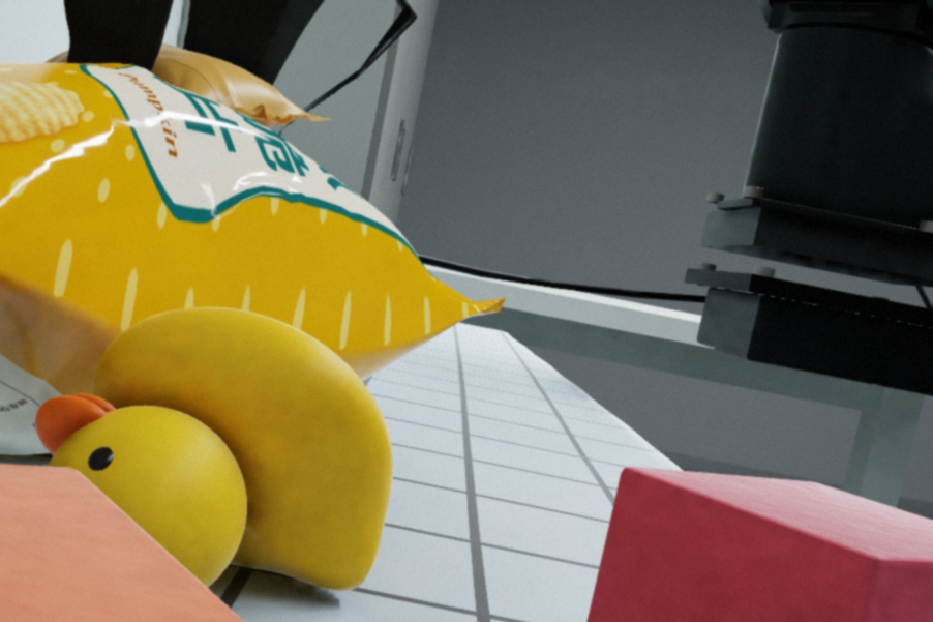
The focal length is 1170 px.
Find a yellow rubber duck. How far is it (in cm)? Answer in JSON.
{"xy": [211, 481], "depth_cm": 15.5}
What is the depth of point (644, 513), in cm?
12.9
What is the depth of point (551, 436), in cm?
41.6
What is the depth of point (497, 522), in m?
0.262
